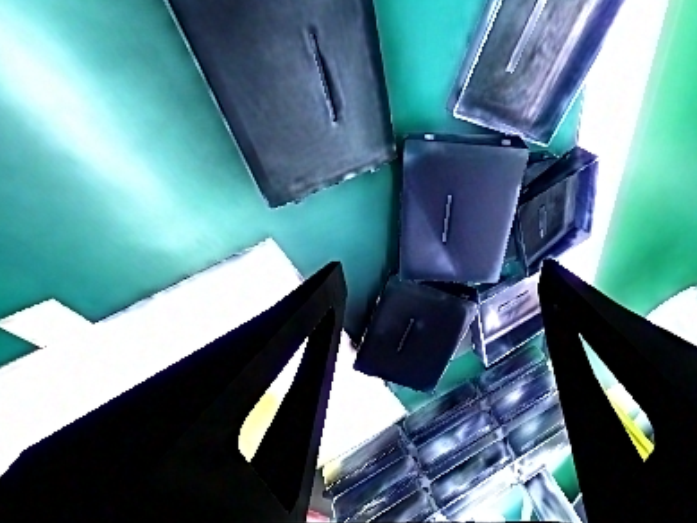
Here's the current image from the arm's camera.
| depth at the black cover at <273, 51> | 10.9cm |
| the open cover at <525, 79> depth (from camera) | 14.1cm |
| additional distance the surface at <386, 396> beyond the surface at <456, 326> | 9.9cm |
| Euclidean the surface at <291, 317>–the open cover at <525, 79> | 14.5cm |
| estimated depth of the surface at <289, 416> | 10.3cm |
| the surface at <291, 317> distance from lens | 8.5cm |
